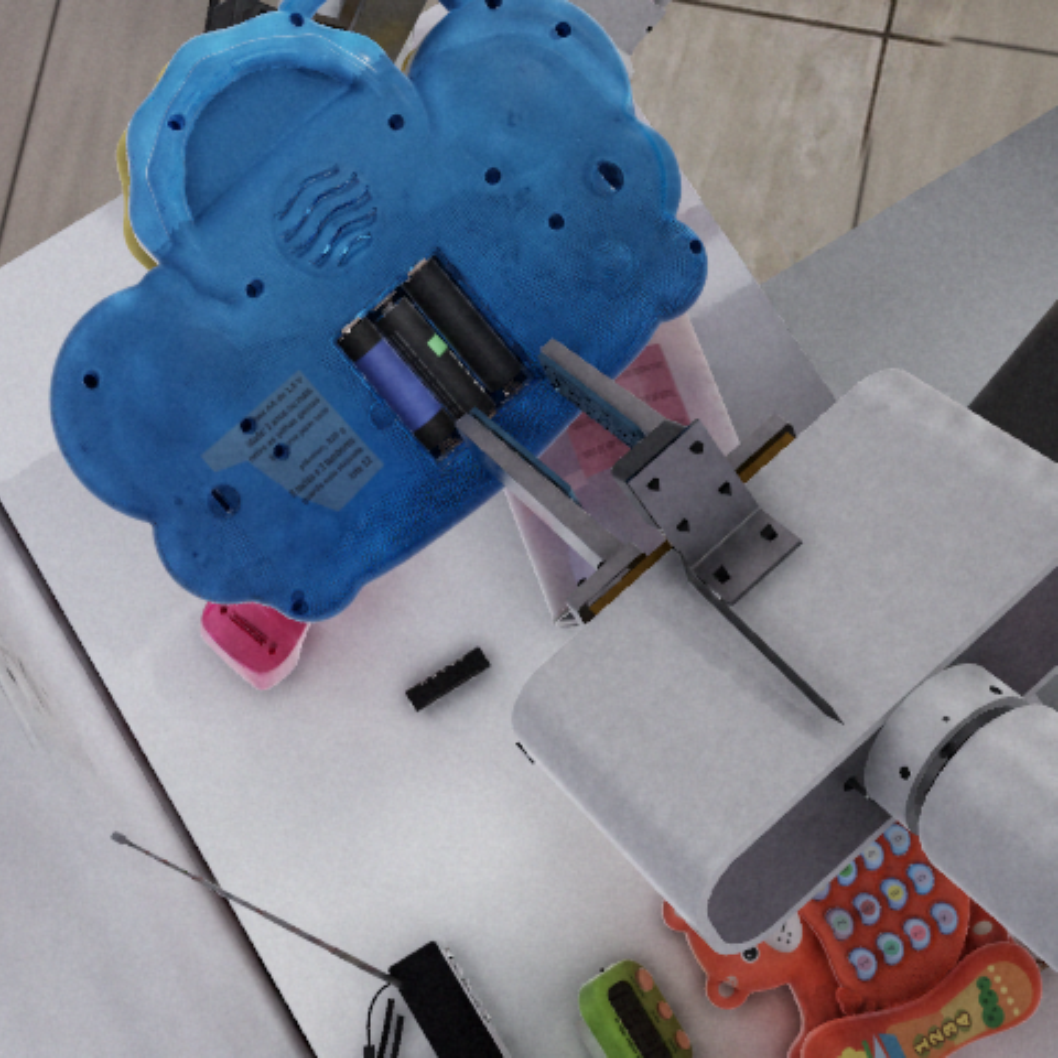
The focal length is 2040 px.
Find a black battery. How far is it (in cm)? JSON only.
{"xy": [446, 318], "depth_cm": 69.5}
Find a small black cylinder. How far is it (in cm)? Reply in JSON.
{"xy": [463, 675], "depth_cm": 114.1}
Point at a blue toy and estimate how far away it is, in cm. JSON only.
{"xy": [258, 170], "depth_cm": 68.2}
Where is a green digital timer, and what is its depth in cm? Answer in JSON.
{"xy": [631, 1008], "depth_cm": 108.0}
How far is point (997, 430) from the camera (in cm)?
57.6
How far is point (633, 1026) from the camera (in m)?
1.07
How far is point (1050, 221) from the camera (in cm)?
182.9
